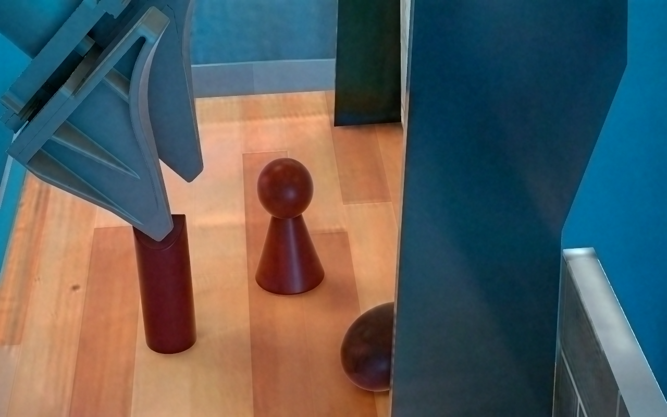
The dark red cylinder located at [166, 304] sits seventy-three centimetres from the camera.
From the lens, the reddish-brown game pawn located at [288, 271] is about seventy-eight centimetres away.
From the lens, the point at [641, 346] is about one hundred twenty-seven centimetres away.
The depth of the point at [173, 234] is seventy-one centimetres.
From the dark red cylinder located at [166, 304] to the reddish-brown game pawn located at [288, 271] it is eight centimetres.
Of the point at [125, 102] and the point at [378, 145], nearest the camera position is the point at [125, 102].
The estimated depth of the point at [86, 97] from the camera is sixty-six centimetres.
A string stretched from the point at [376, 136] to the point at [352, 398] would measure twenty-eight centimetres.
